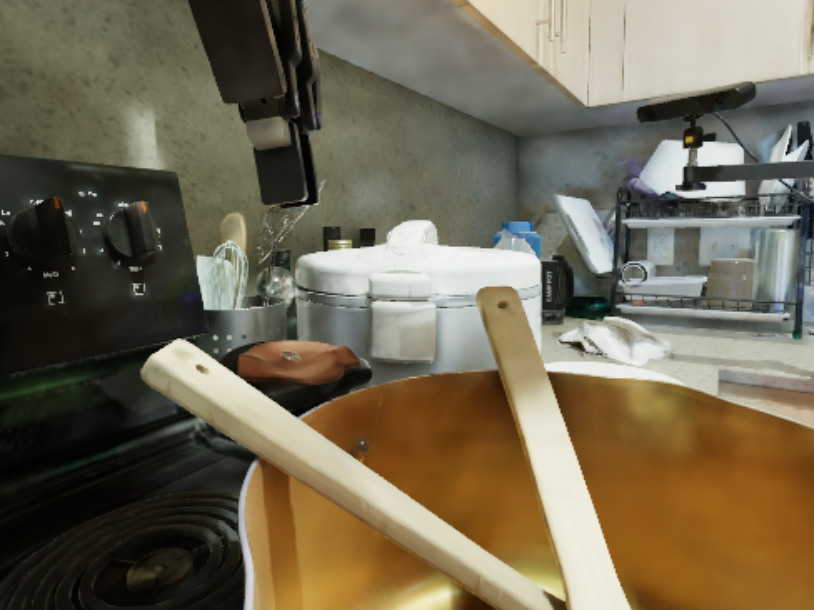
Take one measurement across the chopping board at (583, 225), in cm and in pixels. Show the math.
Real span ≈ 24.3 cm
Endpoints: (567, 196), (609, 271)
Span in pixels = sqrt((609 - 567)^2 + (271 - 196)^2) = 86 px
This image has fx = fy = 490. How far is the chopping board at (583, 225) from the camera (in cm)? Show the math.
Depth = focal length * real span / span in pixels = 490 * 24.3 / 86 = 138.5 cm
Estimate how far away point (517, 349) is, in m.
0.281
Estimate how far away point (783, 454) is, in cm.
20.7
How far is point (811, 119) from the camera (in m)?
1.287
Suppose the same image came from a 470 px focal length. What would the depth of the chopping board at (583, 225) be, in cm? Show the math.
Depth = focal length * real span / span in pixels = 470 * 24.3 / 86 = 132.8 cm
